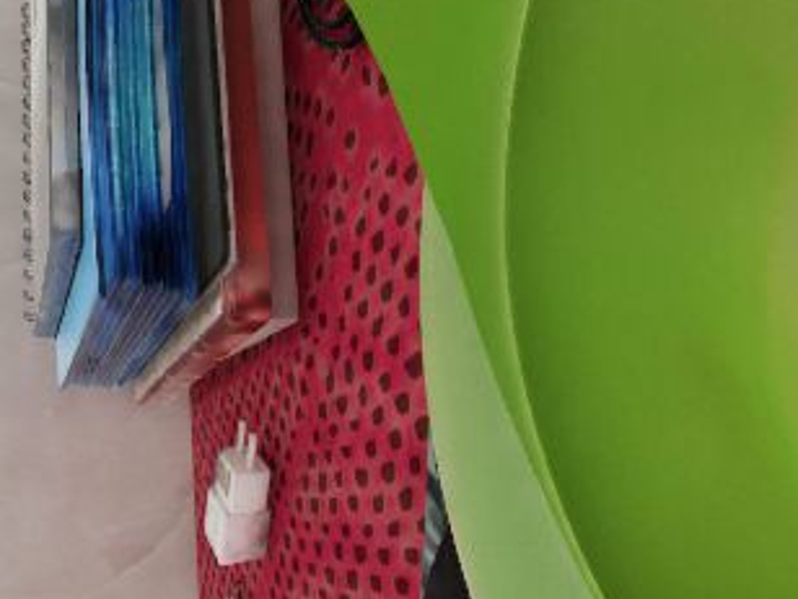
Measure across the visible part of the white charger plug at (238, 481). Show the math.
Physical size ≈ 7.1 cm
Edge pixels: (238, 420), (238, 562)
Size in the image = 562 - 420 = 142 px
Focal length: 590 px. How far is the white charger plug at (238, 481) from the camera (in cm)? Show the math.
Distance from the camera = focal length * physical size / size in the image = 590 * 7.1 / 142 = 29.5 cm
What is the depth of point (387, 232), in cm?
21.0
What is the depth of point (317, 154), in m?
0.256
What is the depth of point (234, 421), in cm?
35.2
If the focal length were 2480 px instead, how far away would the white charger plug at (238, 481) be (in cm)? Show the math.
Distance from the camera = focal length * physical size / size in the image = 2480 * 7.1 / 142 = 124.0 cm
